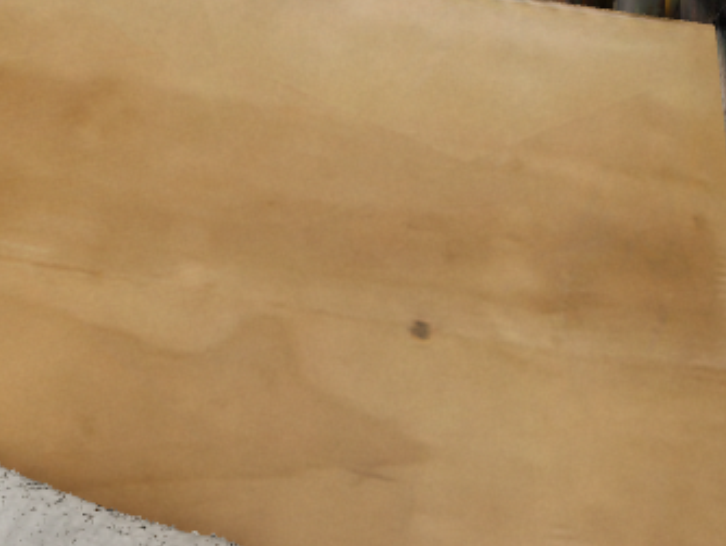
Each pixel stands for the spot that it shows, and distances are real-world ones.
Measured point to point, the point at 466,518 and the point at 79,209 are 15 cm apart.
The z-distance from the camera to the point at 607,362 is 26 cm.
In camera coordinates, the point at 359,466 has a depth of 24 cm.
